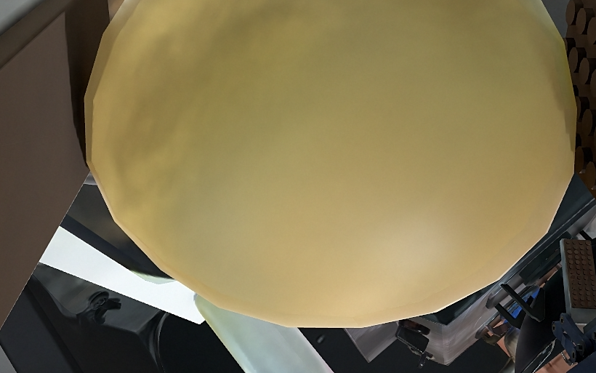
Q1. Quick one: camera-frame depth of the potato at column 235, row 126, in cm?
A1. around 6.8 cm

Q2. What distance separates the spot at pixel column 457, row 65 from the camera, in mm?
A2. around 69 mm

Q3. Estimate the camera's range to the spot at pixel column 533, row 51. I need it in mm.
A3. around 73 mm

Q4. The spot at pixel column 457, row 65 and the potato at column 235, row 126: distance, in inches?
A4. around 0.9 in

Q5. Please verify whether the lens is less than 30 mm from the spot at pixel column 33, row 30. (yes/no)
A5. no

